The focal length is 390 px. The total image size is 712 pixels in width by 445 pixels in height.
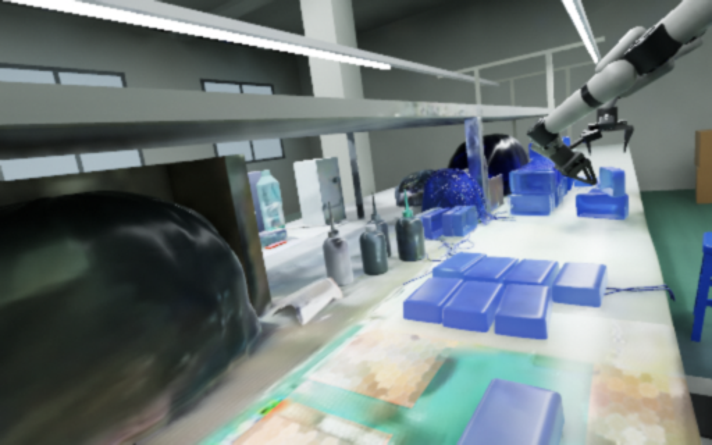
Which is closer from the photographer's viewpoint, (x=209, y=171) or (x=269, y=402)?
(x=269, y=402)

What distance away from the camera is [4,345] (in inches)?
15.71

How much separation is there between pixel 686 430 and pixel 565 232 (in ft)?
2.631

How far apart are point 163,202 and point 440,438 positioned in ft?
1.645

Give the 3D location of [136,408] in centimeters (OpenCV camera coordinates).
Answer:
(-26.9, 22.8, 48.0)

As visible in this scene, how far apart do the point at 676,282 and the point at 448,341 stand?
2575 millimetres

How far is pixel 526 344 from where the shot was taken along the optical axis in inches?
22.85

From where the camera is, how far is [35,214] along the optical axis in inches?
18.44

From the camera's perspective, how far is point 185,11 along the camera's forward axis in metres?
1.234

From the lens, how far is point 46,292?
1.410 feet

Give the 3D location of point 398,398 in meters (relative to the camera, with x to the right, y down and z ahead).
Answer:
(0.054, 0.224, 0.498)

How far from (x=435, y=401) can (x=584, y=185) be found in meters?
1.688

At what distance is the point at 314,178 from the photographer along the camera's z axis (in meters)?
1.724

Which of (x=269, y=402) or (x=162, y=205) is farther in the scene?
(x=162, y=205)

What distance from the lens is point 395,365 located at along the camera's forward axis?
573mm

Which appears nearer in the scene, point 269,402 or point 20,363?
point 20,363

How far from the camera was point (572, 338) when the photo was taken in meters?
0.578
